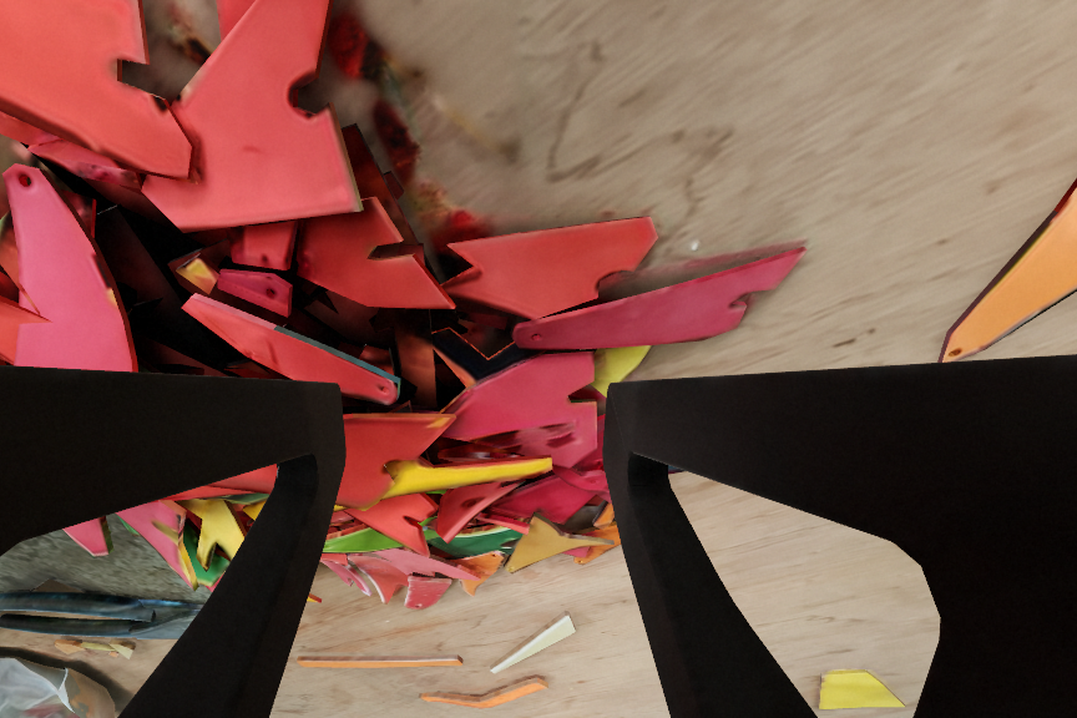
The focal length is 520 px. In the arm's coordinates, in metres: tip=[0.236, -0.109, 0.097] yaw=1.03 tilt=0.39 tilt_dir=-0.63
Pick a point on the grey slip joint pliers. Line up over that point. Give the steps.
Grey slip joint pliers: pixel (171, 625)
Spot straight below the gripper: (486, 246)
Offset right in the picture ~ -0.157 m
Offset up in the picture ~ -0.205 m
Picture right, in the arm's axes = (cos(yaw), sin(yaw)) = (cos(1.03), sin(1.03)) = (0.515, 0.857)
Picture up, in the arm's axes = (-sin(yaw), cos(yaw)) = (-0.857, 0.515)
Move = offset right * picture right + offset up * picture up = -0.157 * (0.515, 0.857) + (-0.205) * (-0.857, 0.515) = (0.095, -0.240) m
Goal = tip + move = (0.236, -0.109) + (0.095, -0.240) = (0.331, -0.349) m
Length of the move = sqrt(0.095**2 + (-0.240)**2) = 0.258 m
Lined up before moving (within 0.02 m)? 0.258 >= 0.02, so no
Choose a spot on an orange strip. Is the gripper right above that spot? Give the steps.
Orange strip: pixel (372, 662)
Spot straight below the gripper: (486, 246)
Offset right in the picture ~ -0.074 m
Offset up in the picture ~ -0.304 m
Picture right, in the arm's axes = (cos(yaw), sin(yaw)) = (cos(1.03), sin(1.03)) = (0.515, 0.857)
Picture up, in the arm's axes = (-sin(yaw), cos(yaw)) = (-0.857, 0.515)
Move = offset right * picture right + offset up * picture up = -0.074 * (0.515, 0.857) + (-0.304) * (-0.857, 0.515) = (0.222, -0.220) m
Goal = tip + move = (0.236, -0.109) + (0.222, -0.220) = (0.458, -0.329) m
Length of the move = sqrt(0.222**2 + (-0.220)**2) = 0.313 m
Lined up (within 0.02 m)? 0.313 >= 0.02, so no
